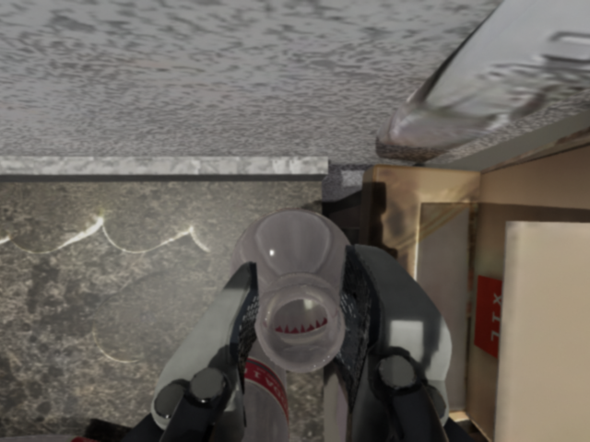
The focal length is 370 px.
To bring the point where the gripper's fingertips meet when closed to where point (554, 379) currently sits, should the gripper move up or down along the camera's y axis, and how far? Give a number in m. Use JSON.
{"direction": "down", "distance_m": 0.047}

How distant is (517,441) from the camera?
15.0cm

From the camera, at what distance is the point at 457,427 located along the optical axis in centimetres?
9.0

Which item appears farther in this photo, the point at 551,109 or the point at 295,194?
the point at 295,194

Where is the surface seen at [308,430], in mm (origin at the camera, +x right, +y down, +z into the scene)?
(16, 249, 438)

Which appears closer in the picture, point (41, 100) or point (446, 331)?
point (446, 331)

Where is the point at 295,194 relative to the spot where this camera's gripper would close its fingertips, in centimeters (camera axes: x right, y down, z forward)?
(-0.1, -4.8, 30.8)

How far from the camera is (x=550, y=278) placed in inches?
5.84

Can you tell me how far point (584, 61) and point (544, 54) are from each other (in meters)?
0.016

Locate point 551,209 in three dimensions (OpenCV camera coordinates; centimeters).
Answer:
(19.9, -0.9, 28.4)

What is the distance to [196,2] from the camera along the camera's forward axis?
0.391ft

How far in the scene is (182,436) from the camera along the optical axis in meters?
0.074

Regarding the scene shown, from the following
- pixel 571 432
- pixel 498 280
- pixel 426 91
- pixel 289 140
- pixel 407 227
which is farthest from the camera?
pixel 407 227

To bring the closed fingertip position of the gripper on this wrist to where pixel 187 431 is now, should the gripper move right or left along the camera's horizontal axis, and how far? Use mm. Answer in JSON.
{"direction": "left", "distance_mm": 23}

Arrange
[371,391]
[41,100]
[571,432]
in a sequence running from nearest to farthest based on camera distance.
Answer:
1. [371,391]
2. [571,432]
3. [41,100]

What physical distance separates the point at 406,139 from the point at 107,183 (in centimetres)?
34.7

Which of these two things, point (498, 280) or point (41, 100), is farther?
point (498, 280)

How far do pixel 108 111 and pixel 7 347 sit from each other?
0.361 m

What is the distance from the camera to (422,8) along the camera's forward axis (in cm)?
12.3

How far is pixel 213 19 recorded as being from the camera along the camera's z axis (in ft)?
0.424

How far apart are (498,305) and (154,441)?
1.083ft

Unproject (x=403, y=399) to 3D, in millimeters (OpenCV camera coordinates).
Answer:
(22, 36, 75)

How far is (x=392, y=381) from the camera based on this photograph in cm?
7.8

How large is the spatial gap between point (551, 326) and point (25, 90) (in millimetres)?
273

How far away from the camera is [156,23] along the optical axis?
131mm

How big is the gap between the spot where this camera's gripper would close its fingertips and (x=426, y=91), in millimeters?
112

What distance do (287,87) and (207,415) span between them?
160mm
